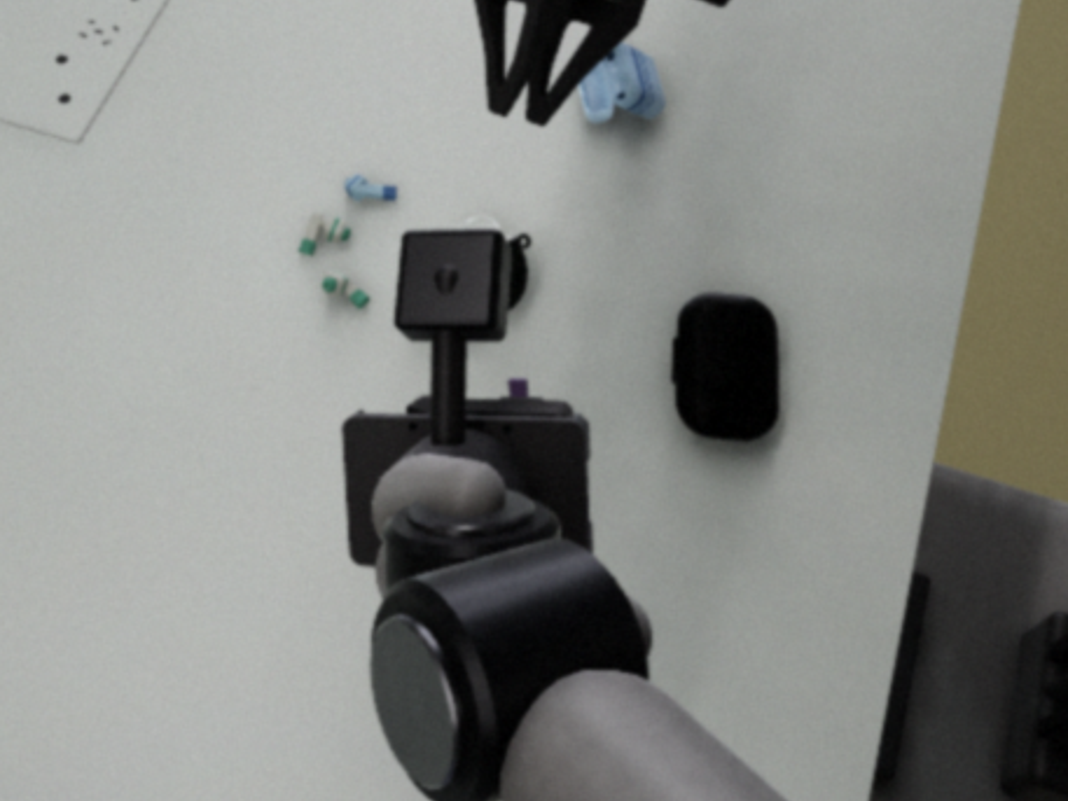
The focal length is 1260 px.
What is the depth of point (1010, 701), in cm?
118.2
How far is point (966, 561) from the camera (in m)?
1.248
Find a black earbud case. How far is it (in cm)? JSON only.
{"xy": [716, 332], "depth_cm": 72.6}
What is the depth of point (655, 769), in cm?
29.2
